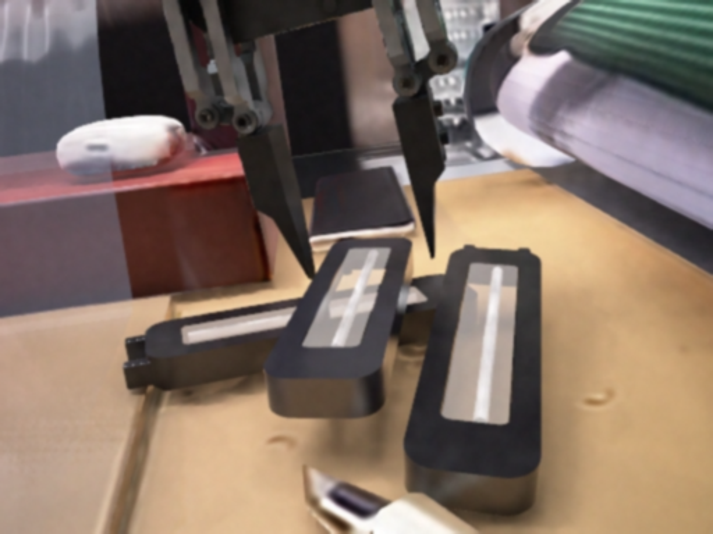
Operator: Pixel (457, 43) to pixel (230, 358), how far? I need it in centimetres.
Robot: 34.3 cm
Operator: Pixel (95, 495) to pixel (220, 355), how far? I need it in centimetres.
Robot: 6.1 cm
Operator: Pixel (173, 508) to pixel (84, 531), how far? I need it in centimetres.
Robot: 2.2 cm
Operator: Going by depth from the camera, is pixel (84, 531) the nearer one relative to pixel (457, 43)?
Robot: Yes
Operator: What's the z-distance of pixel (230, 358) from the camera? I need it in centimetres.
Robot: 23.2 cm
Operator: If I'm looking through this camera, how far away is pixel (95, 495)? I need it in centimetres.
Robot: 18.2 cm
